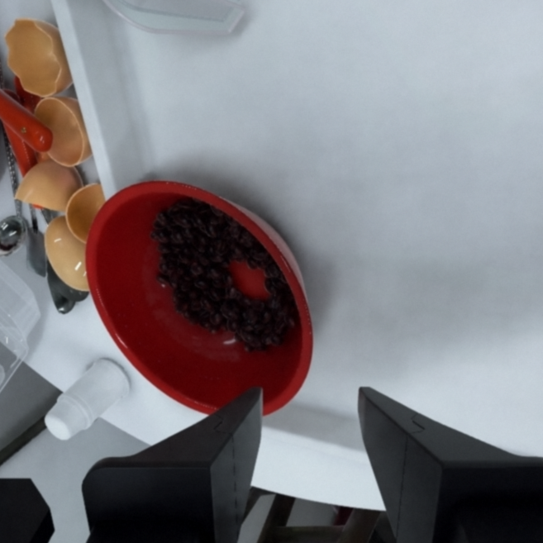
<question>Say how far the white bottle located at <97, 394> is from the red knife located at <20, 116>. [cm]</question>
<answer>24.5 cm</answer>
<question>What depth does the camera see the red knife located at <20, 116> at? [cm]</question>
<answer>30.5 cm</answer>
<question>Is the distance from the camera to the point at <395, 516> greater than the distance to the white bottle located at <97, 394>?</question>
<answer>No</answer>
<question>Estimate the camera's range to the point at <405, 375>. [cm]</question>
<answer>30.8 cm</answer>
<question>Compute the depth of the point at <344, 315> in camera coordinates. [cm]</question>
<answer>30.9 cm</answer>
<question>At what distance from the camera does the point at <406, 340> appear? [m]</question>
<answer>0.296 m</answer>
